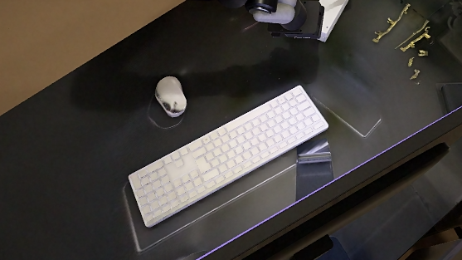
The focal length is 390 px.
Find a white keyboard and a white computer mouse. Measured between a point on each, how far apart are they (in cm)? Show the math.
White keyboard: at (216, 168), depth: about 81.0 cm
White computer mouse: at (176, 106), depth: about 87.4 cm
Offset across the image: about 16.1 cm
Depth offset = 87.4 - 81.0 = 6.4 cm
Distance = sqrt(offset across the image^2 + depth offset^2) = sqrt(16.1^2 + 6.4^2) = 17.3 cm
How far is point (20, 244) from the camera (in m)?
0.789
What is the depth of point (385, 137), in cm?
84.2
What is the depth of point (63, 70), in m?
1.881
